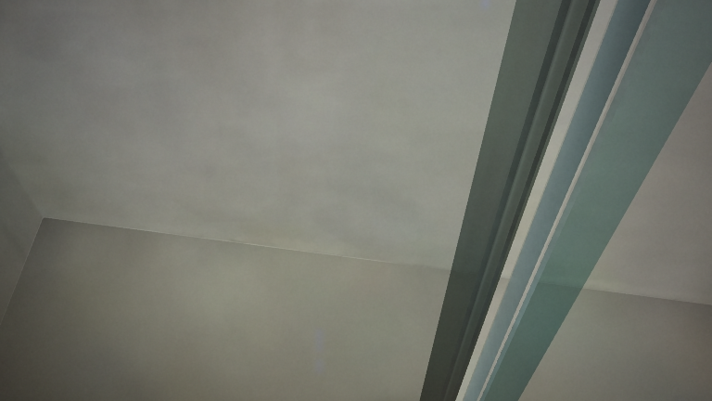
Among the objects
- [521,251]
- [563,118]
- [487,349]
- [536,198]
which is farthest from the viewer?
[536,198]

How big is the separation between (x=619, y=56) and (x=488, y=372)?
0.242ft

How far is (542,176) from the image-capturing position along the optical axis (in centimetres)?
130.0

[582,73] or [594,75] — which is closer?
[594,75]

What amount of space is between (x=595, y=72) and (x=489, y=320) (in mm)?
1521

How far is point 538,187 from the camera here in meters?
1.326

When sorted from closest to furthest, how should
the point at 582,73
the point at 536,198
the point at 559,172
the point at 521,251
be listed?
the point at 559,172, the point at 521,251, the point at 582,73, the point at 536,198

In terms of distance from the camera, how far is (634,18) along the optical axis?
6.4 centimetres

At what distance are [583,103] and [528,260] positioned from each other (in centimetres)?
2.8

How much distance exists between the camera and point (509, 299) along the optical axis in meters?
0.114

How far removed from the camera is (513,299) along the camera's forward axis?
111 millimetres

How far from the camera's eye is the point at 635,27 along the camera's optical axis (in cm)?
6.3

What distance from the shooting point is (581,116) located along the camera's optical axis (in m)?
0.079

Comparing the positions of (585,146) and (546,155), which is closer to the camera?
(585,146)

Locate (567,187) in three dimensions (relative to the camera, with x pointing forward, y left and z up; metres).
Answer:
(0.083, -0.022, 0.001)

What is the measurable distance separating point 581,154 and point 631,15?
0.017m

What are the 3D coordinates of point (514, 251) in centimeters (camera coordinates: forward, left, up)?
(151.5, -29.5, -9.4)

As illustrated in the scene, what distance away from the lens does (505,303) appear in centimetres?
11.8

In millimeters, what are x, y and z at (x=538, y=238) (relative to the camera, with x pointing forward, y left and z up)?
(97, -22, -4)

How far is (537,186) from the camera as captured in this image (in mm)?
1324

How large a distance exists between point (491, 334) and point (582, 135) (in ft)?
0.194

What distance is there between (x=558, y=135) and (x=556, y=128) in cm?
1.8

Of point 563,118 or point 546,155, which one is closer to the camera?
point 563,118
